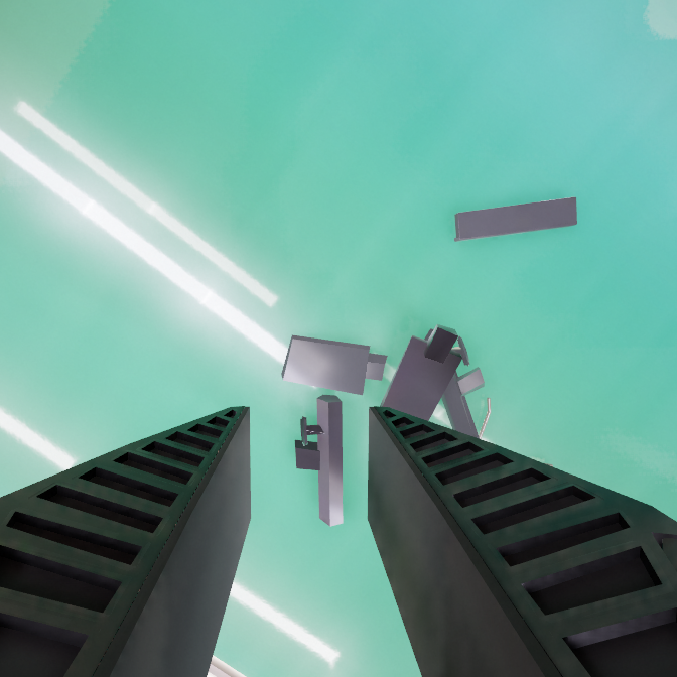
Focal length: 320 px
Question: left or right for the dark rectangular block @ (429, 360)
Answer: right

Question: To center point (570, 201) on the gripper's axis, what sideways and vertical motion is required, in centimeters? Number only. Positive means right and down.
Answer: [8.6, -7.1]

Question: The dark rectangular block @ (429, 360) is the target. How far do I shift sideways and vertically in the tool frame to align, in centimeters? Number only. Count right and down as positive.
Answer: [3.9, -2.0]

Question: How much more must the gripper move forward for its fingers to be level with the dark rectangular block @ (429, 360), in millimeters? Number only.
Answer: 30

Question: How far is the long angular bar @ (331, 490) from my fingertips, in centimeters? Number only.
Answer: 4.5

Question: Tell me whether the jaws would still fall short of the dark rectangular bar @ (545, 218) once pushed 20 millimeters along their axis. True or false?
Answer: true

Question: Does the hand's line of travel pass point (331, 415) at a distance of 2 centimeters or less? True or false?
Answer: true

